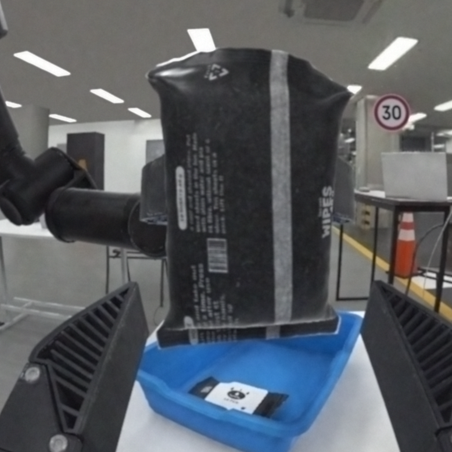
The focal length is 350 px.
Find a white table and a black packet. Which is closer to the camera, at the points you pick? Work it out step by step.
White table: pixel (36, 232), depth ≈ 171.2 cm
Black packet: pixel (273, 154), depth ≈ 12.4 cm
Comparison: 12.4 < 171.2
Closer to the camera: black packet
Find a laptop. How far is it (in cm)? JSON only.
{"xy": [400, 183], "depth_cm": 171.3}
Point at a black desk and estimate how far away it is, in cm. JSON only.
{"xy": [397, 207], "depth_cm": 161.4}
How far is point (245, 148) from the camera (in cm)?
12.4
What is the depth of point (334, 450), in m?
0.318
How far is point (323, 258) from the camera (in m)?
0.131
